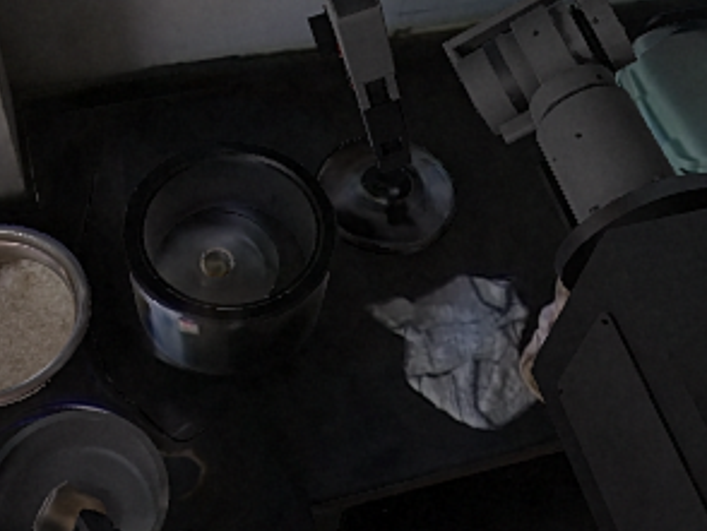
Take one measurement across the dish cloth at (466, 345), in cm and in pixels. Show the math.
Real size ≈ 21.3 cm
Edge pixels: (420, 274), (513, 417)
Size in the image = √((513 - 420)² + (417 - 274)²) = 171 px
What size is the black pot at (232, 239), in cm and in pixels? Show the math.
Real size ≈ 27.1 cm
Edge pixels: (192, 369), (253, 144)
Size in the image = √((253 - 192)² + (369 - 144)²) = 233 px
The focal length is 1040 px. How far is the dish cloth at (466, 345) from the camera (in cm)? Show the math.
Distance from the camera = focal length · real size / size in the image = 1040 · 21.3 / 171 = 129.5 cm
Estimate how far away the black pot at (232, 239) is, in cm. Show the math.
Distance from the camera = focal length · real size / size in the image = 1040 · 27.1 / 233 = 121.0 cm
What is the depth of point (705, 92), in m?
1.44
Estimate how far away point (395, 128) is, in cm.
112.5
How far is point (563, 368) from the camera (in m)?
0.90
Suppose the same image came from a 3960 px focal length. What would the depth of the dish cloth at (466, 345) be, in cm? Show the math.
Distance from the camera = focal length · real size / size in the image = 3960 · 21.3 / 171 = 493.3 cm
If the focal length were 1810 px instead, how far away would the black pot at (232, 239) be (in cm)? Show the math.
Distance from the camera = focal length · real size / size in the image = 1810 · 27.1 / 233 = 210.5 cm
